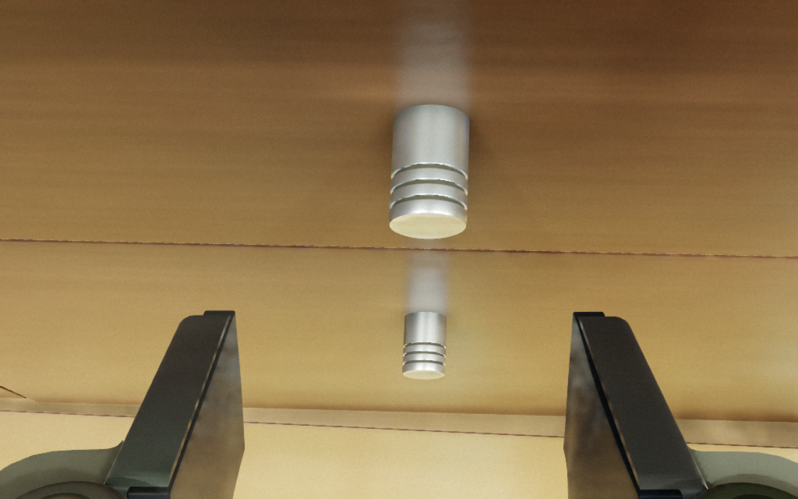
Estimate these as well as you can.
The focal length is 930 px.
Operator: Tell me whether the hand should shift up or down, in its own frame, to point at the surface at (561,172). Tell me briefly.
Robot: The gripper should go up.
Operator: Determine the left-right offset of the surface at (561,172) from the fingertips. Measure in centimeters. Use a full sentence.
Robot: The left-right offset of the surface at (561,172) with respect to the end effector is 2.7 centimeters to the right.
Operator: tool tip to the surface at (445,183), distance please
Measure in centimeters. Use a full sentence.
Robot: From the end effector fingertips to the surface at (445,183) it is 3.0 centimeters.
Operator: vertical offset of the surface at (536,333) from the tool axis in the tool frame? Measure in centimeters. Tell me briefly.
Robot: It's 6.2 centimeters down.
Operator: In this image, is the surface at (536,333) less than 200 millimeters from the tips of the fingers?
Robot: yep
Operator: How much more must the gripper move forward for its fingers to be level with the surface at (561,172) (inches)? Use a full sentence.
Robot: Counting only the direction the gripper points, the surface at (561,172) is ahead of the jaw tips by 1.8 inches.
